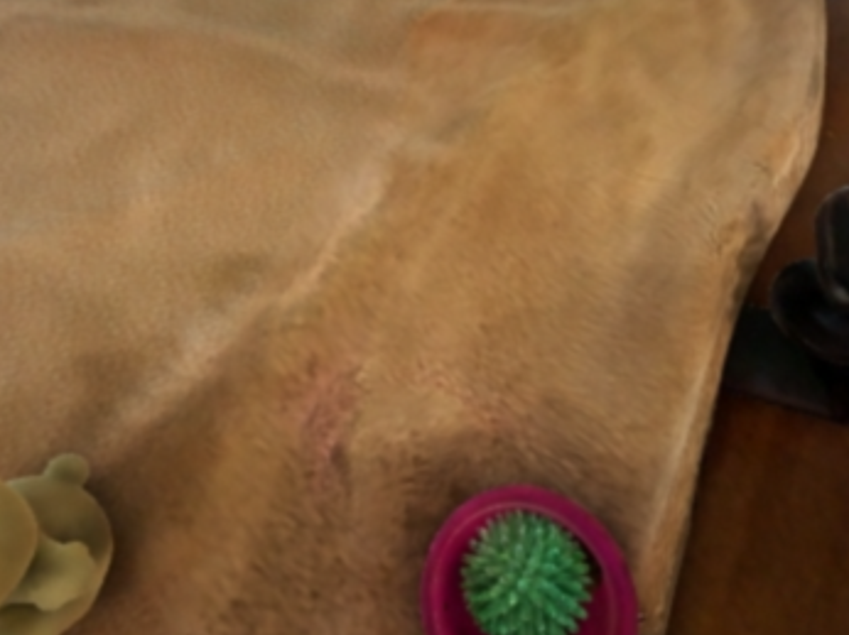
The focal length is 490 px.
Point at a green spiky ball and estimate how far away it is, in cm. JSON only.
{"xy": [541, 570], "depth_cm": 13.6}
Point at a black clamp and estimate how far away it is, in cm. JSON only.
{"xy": [840, 329], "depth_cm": 16.9}
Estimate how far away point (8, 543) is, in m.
0.109
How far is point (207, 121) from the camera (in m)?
0.279
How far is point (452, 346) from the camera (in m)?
0.205
